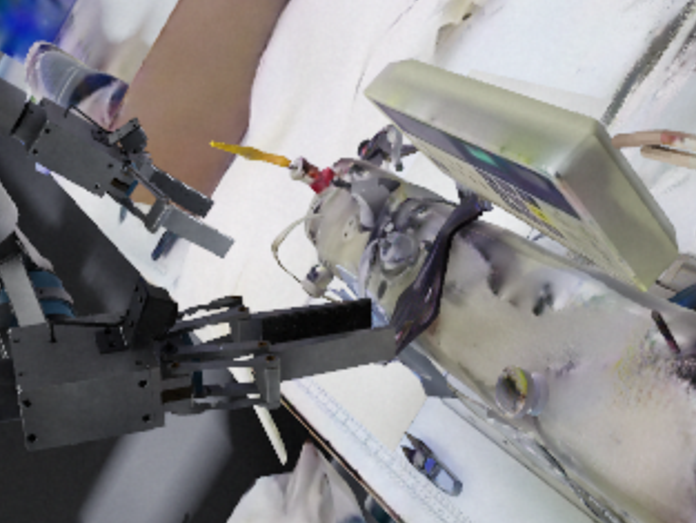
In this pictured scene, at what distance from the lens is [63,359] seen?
0.677 meters

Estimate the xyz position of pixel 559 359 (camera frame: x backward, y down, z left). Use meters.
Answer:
(-0.647, 0.052, -0.111)

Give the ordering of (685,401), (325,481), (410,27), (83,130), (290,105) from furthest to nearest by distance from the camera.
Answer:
(325,481) → (290,105) → (410,27) → (83,130) → (685,401)

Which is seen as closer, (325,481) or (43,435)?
(43,435)

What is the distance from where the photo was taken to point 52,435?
0.662 meters

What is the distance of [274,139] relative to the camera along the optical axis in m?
1.585

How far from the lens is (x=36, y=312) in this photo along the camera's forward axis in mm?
1144

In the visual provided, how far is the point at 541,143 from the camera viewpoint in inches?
23.18

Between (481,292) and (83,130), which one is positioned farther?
(83,130)

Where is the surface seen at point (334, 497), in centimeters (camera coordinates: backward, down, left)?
(-191.2, 37.8, 2.2)

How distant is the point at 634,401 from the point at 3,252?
0.784 metres

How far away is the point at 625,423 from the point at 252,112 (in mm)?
1202

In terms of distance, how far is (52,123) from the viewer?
41.48 inches

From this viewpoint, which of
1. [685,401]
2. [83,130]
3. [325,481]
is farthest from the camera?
[325,481]

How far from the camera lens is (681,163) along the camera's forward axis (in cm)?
53.0

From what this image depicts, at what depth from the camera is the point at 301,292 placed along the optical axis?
1398 mm

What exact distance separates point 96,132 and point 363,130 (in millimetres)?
399

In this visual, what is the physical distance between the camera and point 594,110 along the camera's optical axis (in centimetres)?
112.9

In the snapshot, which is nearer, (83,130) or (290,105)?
(83,130)

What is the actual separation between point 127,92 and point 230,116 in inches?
6.24

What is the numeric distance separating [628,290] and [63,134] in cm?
59.2

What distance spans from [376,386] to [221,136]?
68.0cm

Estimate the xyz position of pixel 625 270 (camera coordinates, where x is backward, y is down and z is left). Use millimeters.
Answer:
(-598, 5, -135)
